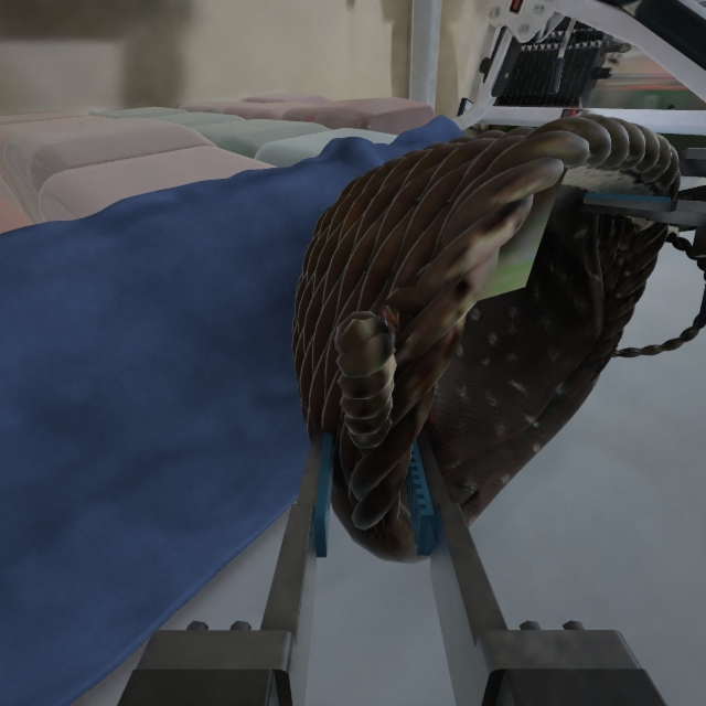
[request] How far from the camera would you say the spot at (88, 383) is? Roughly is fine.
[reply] 17cm
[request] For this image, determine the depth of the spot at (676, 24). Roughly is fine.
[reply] 81cm
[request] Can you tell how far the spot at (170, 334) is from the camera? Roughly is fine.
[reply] 19cm
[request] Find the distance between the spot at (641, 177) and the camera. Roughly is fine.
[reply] 22cm
